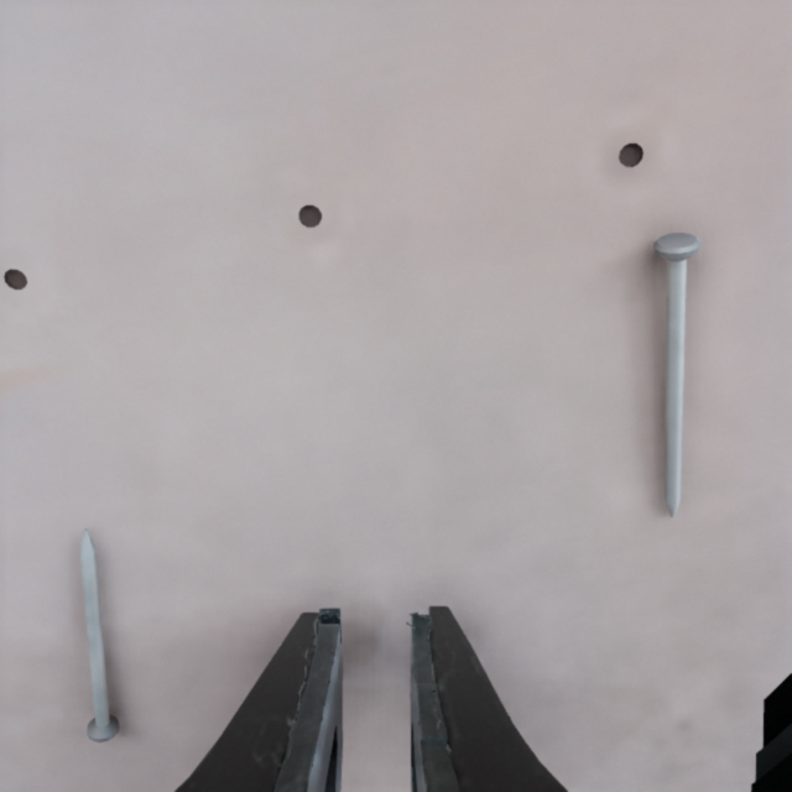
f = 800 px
**How far forward is pixel (749, 0), measured from the fingertips along where the gripper points (mm)? Return JSON.**
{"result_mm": 7}

**Distance from the end of the fingers to pixel (571, 266), please. Answer in mm. Return JSON.**
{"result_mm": 55}

**Q: fingertip offset to pixel (37, 201) in gripper frame (mm)? Return JSON. Use signs: + is right and down and forward.**
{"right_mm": -35, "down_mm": -58, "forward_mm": 7}

